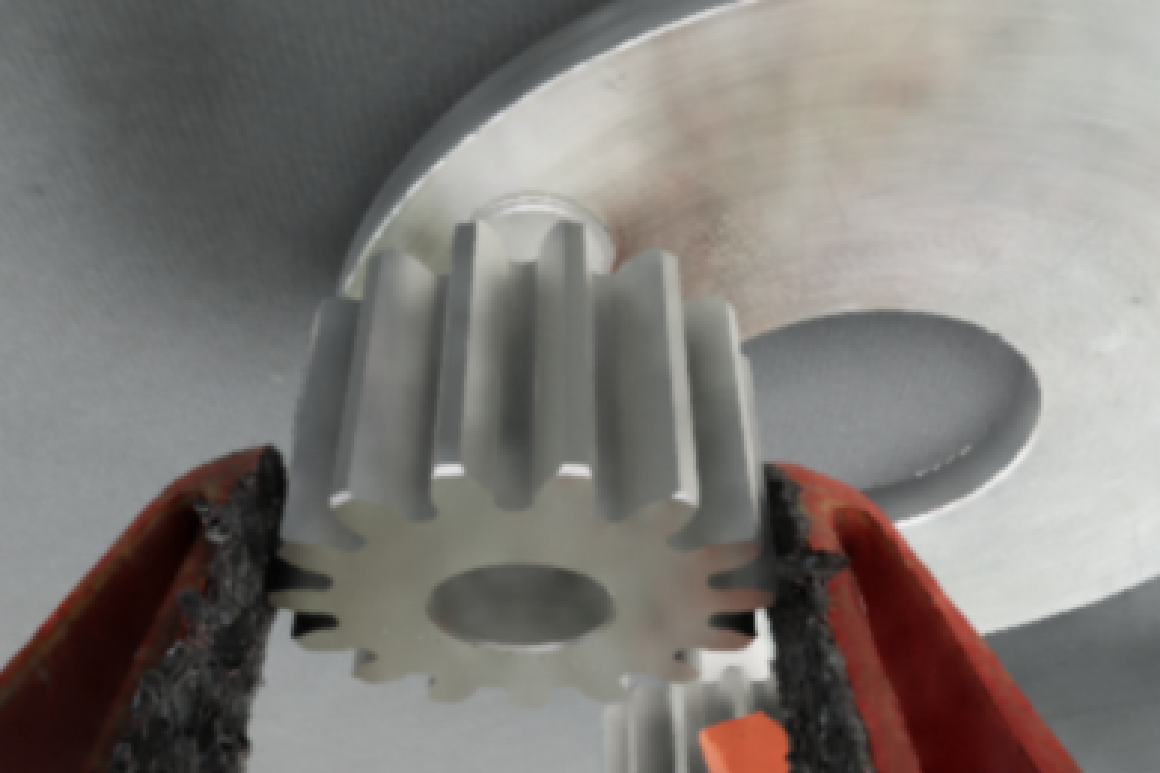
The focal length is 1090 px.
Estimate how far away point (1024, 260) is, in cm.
11.9
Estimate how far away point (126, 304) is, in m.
0.14
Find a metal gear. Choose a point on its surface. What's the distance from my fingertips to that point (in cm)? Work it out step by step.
Where the fingertips would meet: at (526, 514), depth ≈ 10.5 cm
Metal gear: at (608, 447), depth ≈ 8.3 cm
Forward = object depth - fingertip depth = 8.3 - 10.5 = -2.2 cm
Right of the fingertips ≈ 0.7 cm
Down from the fingertips ≈ -0.8 cm
Straight-line distance = √(forward² + right² + down²) = √((-2.2)² + 0.7² + (-0.8)²) = 2.4 cm
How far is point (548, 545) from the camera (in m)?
0.08
